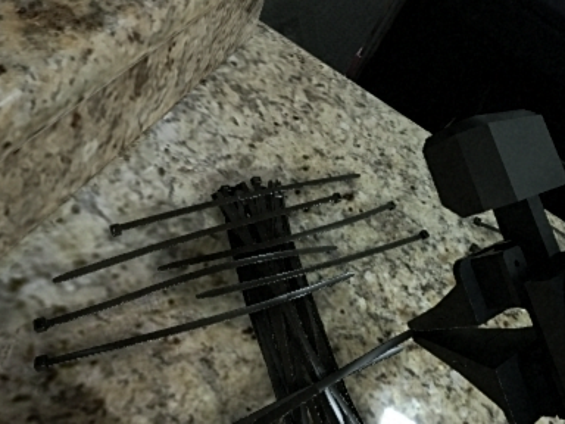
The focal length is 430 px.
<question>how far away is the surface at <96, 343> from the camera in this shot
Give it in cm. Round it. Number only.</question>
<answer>25</answer>
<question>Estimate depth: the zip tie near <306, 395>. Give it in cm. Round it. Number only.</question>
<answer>21</answer>
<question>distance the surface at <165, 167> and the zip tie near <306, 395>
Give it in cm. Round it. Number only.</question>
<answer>19</answer>
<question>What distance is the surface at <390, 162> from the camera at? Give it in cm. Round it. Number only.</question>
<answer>39</answer>
